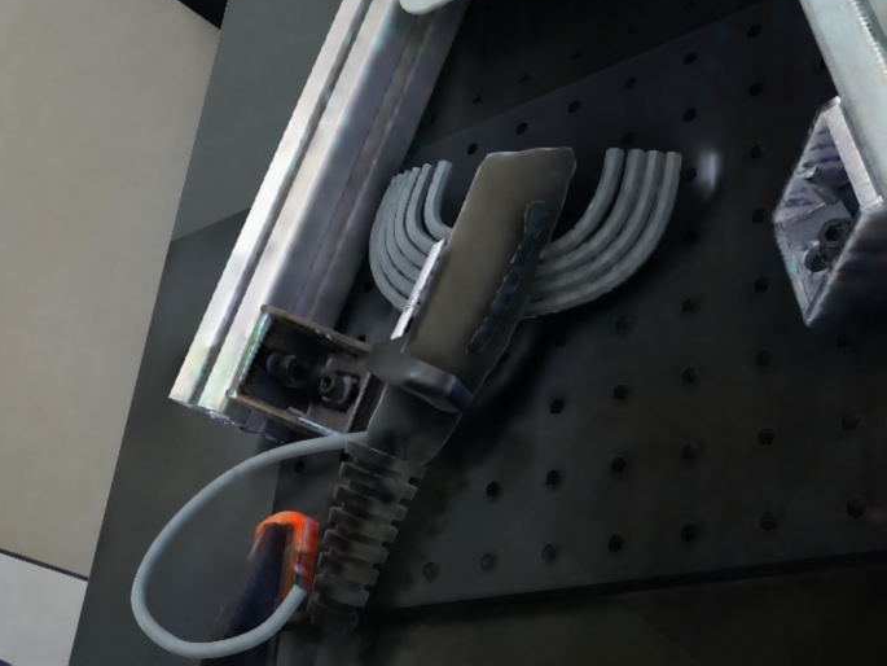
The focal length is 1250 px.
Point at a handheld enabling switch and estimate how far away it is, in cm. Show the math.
Pixel: (473, 266)
Edges: (313, 579), (548, 147)
Apparent size = sqrt((548 - 313)^2 + (579 - 147)^2) = 492 px
Actual size ≈ 17.2 cm
Depth = focal length * actual size / apparent size = 1250 * 17.2 / 492 = 43.7 cm
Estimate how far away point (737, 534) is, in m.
0.357
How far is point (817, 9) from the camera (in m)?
0.365
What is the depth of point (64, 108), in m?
1.453
